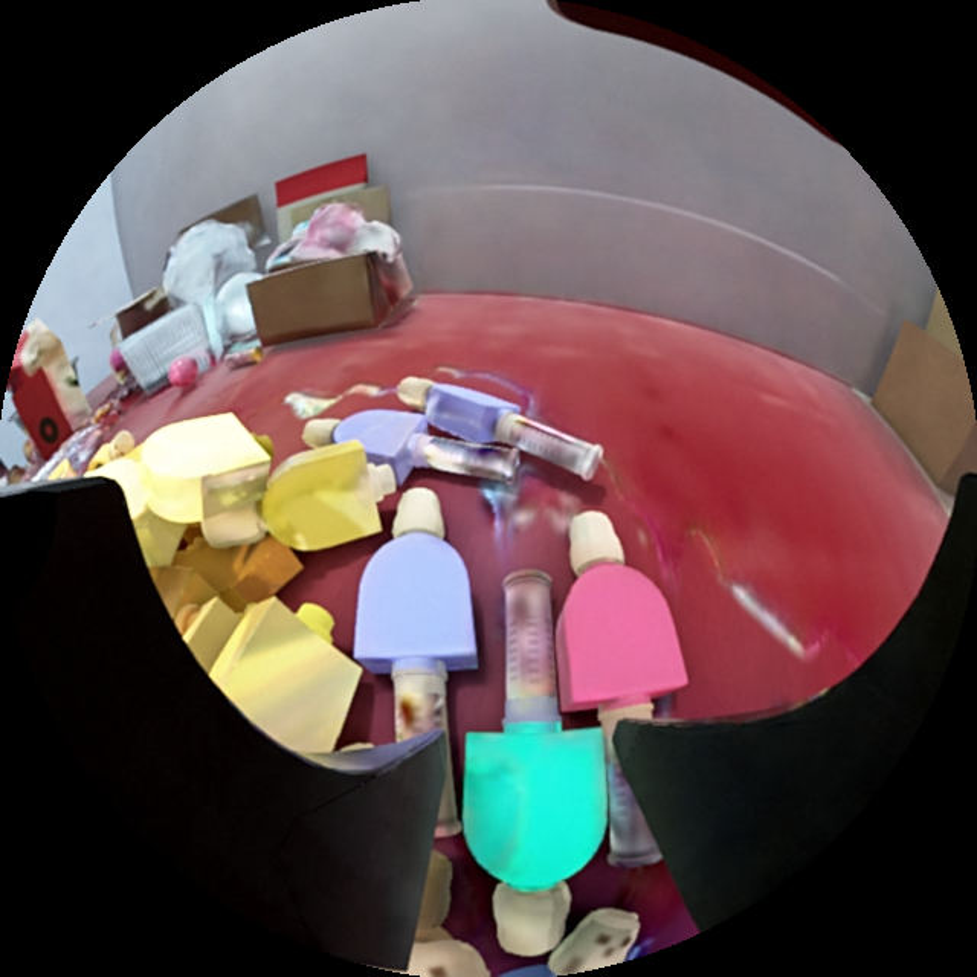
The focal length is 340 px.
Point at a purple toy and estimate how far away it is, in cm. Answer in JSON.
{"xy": [393, 437], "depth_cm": 22.1}
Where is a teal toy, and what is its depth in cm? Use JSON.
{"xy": [525, 814], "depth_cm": 7.6}
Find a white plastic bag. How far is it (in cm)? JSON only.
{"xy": [196, 251], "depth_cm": 37.3}
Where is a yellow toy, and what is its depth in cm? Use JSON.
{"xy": [303, 515], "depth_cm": 15.8}
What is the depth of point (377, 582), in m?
0.143
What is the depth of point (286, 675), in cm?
9.3
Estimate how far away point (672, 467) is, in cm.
23.7
